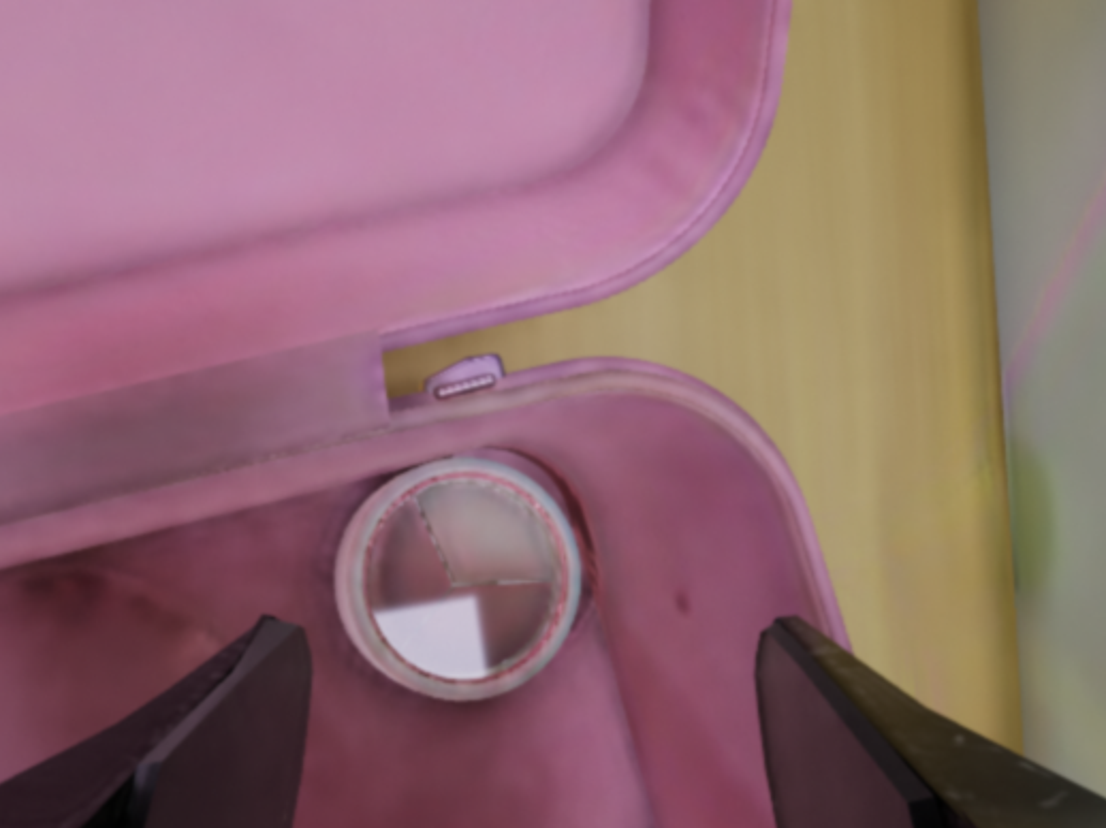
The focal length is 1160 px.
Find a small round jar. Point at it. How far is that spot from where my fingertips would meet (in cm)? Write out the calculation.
Where the fingertips would meet: at (527, 612), depth ≈ 14.5 cm
Small round jar: at (460, 613), depth ≈ 22.9 cm
Forward = object depth - fingertip depth = 22.9 - 14.5 = 8.4 cm
Right of the fingertips ≈ -1.6 cm
Down from the fingertips ≈ 1.2 cm
Straight-line distance = √(forward² + right² + down²) = √(8.4² + (-1.6)² + 1.2²) = 8.6 cm
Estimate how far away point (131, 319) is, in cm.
15.3
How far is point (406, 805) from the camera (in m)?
0.241
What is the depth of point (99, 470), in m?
0.137
